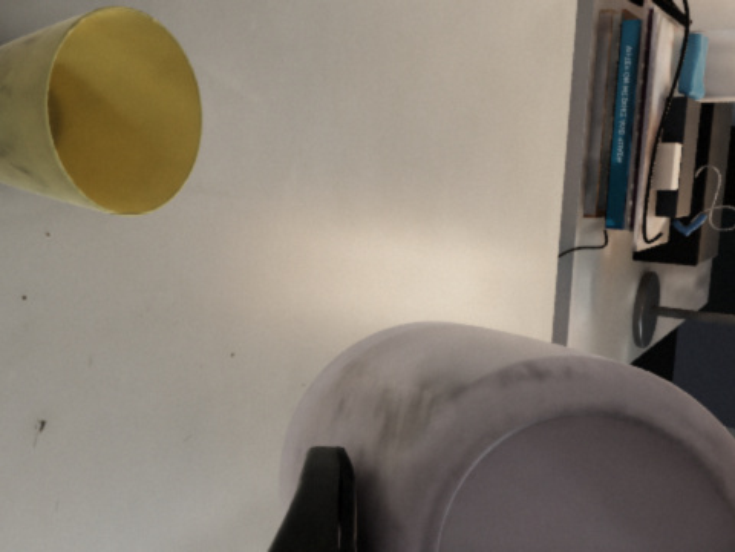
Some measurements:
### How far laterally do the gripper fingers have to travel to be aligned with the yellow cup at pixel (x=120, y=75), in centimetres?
left: 10.7 centimetres

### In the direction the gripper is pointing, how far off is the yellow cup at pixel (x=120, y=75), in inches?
9.0 inches

